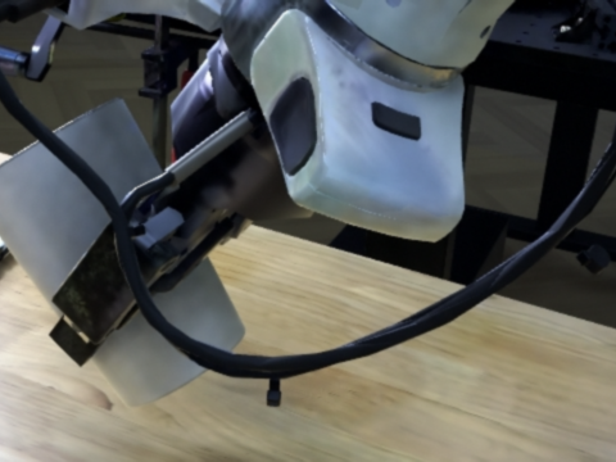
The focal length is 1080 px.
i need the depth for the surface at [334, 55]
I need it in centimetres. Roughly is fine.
Approx. 37 cm

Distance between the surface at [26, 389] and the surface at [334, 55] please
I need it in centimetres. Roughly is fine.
Approx. 29 cm

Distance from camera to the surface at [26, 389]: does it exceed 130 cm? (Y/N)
N

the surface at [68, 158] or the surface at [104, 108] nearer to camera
The surface at [68, 158]

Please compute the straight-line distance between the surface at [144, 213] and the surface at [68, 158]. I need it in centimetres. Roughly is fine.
Approx. 11 cm

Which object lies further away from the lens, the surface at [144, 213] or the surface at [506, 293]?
The surface at [506, 293]

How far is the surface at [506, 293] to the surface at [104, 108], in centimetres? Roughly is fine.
Approx. 174 cm

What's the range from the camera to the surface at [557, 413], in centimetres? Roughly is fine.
Approx. 59 cm

